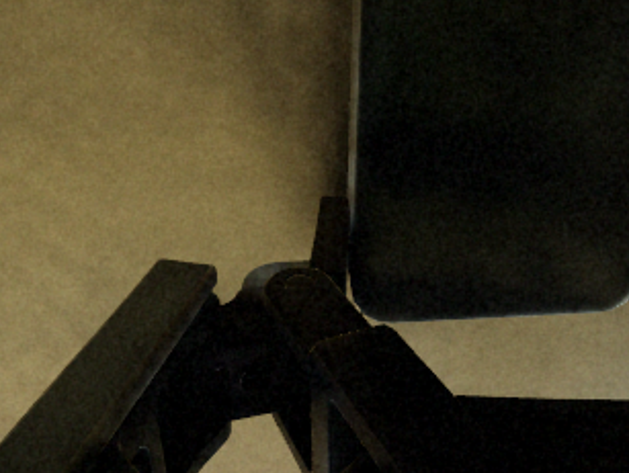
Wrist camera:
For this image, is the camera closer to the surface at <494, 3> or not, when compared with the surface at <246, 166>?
Yep.
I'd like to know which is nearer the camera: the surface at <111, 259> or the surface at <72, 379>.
surface at <72, 379>
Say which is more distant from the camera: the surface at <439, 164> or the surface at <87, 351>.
surface at <439, 164>
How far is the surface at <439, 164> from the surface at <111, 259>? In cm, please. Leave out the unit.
8.2
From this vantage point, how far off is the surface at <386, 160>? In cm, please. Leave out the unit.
13.6
